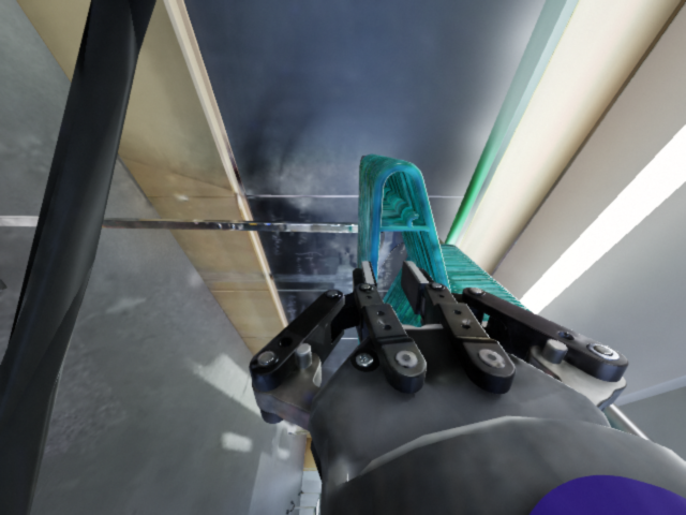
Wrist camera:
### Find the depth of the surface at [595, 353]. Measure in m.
0.077m

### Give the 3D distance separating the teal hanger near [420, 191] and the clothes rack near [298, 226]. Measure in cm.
49.7cm

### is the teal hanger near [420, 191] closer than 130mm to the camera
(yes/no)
no

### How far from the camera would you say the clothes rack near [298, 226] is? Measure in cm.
66.1cm

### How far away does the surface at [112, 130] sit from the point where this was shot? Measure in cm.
2.6cm

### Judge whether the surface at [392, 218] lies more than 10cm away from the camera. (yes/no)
yes

